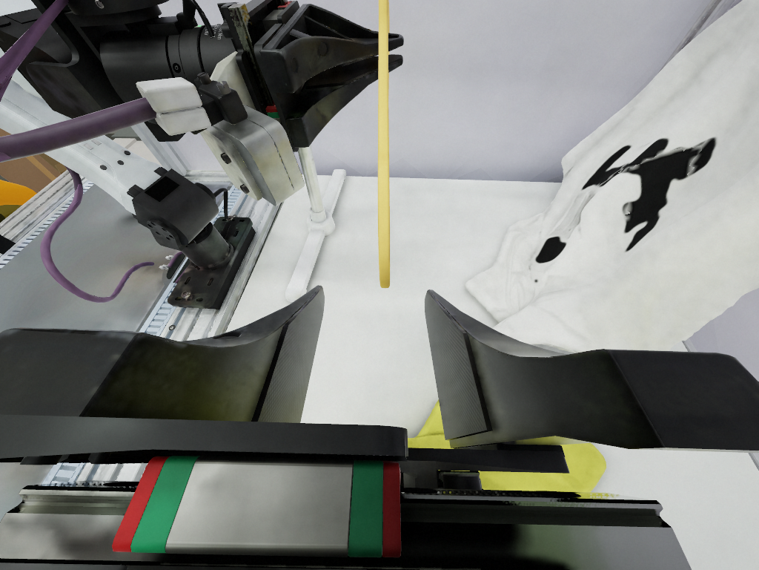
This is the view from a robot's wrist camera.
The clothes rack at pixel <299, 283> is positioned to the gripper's left.
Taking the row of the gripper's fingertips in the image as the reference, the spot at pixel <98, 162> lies above it.
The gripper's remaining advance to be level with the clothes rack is 16 centimeters.
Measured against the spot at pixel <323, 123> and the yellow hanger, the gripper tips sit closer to the yellow hanger.
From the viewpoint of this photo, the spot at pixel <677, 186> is 28 centimeters away.
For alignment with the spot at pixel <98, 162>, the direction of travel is left.
